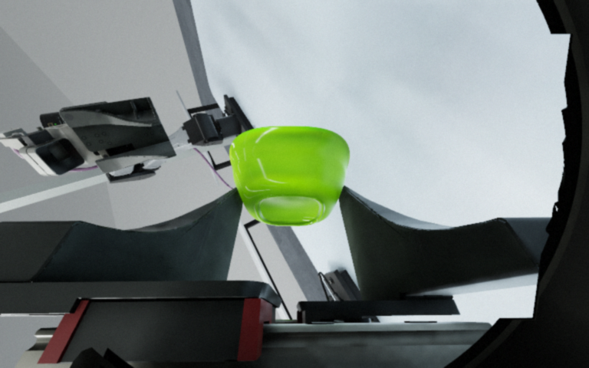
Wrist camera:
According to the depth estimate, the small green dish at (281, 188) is 0.119 m from the camera.
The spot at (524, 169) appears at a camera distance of 0.133 m.
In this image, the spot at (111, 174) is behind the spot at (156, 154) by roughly 0.250 m.
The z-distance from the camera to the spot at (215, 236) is 0.104 m.
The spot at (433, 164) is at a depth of 0.183 m.
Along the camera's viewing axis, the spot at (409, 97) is 0.178 m out.
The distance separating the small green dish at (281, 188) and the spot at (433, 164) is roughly 0.157 m.
